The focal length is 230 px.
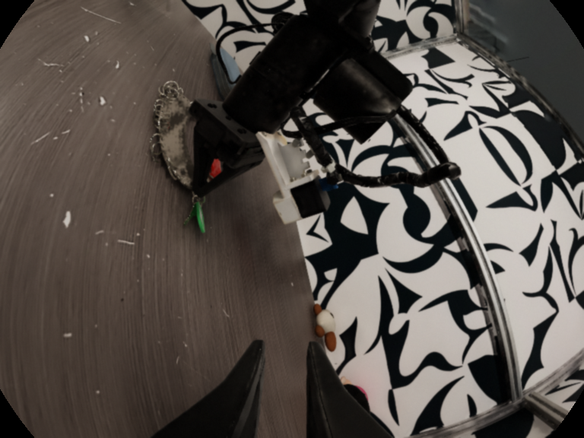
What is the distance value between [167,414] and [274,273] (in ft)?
0.948

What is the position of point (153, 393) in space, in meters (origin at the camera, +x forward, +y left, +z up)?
(0.122, 0.107, -0.135)

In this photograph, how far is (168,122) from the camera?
0.243 meters

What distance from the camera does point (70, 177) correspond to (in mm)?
123

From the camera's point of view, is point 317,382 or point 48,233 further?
point 48,233

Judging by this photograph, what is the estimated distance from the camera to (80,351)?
0.292ft

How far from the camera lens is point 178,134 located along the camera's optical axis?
10.29 inches

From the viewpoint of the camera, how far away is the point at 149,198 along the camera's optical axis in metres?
0.203

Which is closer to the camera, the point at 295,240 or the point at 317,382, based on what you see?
the point at 317,382

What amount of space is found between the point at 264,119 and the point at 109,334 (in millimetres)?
211

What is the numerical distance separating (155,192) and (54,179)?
11.1cm

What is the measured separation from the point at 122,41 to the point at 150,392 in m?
0.411

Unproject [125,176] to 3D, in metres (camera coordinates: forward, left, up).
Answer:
(0.181, 0.159, 0.041)

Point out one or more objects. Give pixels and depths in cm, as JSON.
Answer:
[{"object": "green key tag", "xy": [196, 204], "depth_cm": 25.0}]

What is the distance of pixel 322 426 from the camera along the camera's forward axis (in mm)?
43

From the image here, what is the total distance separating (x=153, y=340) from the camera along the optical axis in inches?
5.83

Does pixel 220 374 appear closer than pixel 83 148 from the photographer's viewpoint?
No

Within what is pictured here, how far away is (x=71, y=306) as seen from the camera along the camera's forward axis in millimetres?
97
